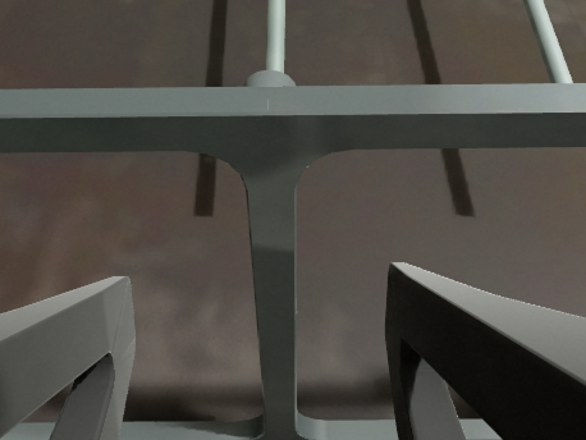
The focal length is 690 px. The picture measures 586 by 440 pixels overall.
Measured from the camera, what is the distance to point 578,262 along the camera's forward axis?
0.330 m

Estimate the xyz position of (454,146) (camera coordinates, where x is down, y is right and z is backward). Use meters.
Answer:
(-0.015, 0.033, -0.142)

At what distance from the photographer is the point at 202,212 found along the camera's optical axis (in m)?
0.350

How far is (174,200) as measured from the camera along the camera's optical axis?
1.165 feet

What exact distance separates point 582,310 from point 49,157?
0.280 metres

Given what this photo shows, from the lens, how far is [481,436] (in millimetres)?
266

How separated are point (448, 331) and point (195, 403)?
22.5 centimetres

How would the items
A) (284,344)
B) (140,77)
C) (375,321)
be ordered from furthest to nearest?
(140,77) > (375,321) > (284,344)

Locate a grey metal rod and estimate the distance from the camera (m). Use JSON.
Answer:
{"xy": [540, 26], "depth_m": 0.321}

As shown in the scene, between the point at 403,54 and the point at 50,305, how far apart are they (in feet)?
1.226

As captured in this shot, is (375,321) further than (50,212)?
No

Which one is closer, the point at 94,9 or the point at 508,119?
the point at 508,119

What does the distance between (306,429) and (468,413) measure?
69mm

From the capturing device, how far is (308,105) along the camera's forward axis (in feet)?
0.447

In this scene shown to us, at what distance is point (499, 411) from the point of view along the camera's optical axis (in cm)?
6.3

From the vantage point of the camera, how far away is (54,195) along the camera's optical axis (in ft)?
1.173

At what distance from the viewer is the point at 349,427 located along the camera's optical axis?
268 mm

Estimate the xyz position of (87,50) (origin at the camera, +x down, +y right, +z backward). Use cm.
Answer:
(-10.8, -13.1, -43.4)
